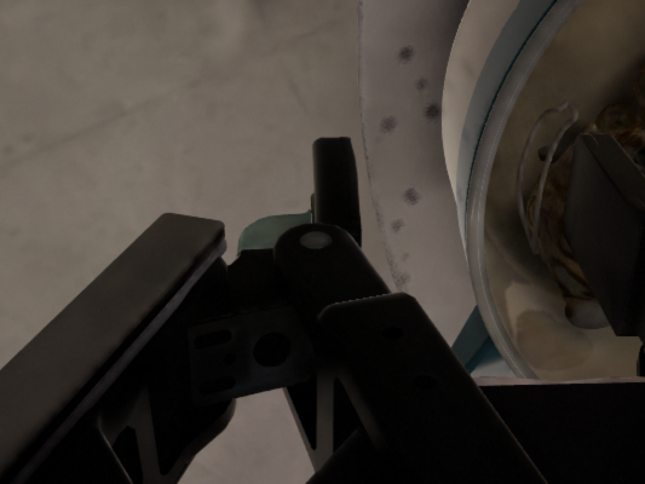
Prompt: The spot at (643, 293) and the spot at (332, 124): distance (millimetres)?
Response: Looks like 692 mm.

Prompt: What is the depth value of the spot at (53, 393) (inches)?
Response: Close to 3.5 in.

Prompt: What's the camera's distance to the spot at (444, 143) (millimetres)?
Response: 194 mm, roughly.

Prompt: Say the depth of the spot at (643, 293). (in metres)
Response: About 0.137 m from the camera.

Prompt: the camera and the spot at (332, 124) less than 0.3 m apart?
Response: nope

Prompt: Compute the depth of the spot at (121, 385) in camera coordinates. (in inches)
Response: Around 3.9 in.

